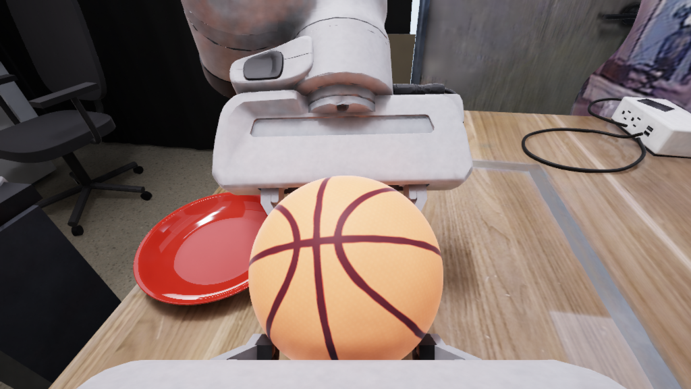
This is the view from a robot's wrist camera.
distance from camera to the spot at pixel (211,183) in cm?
Around 195.7 centimetres.
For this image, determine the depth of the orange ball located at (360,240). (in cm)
Around 13.5 centimetres.
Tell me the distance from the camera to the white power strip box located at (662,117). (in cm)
Around 47.8 centimetres.
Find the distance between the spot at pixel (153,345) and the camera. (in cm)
Around 25.6 centimetres.
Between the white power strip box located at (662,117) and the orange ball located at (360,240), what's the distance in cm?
Around 62.4 centimetres.
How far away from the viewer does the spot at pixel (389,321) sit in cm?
Around 13.3 centimetres.
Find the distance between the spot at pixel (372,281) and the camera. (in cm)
Around 13.1 centimetres.
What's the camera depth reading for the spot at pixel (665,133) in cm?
Around 45.9 centimetres.
